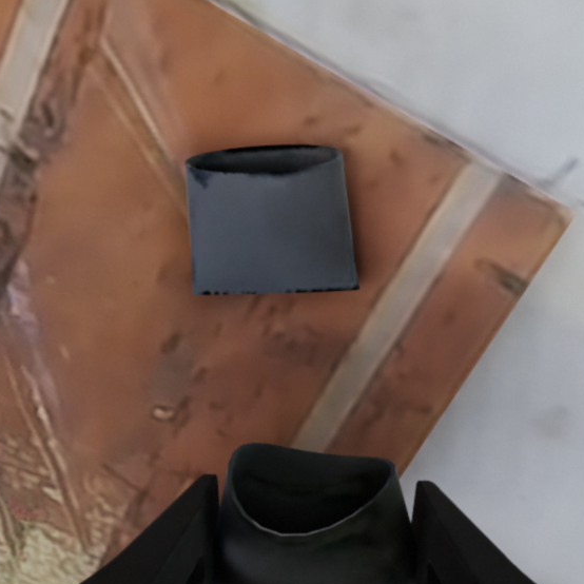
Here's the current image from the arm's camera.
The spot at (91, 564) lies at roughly 157 millimeters from the camera.
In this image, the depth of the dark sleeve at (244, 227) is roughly 113 millimeters.
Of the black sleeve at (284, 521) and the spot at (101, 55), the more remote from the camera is the spot at (101, 55).
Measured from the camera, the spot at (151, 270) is 136 millimeters away.
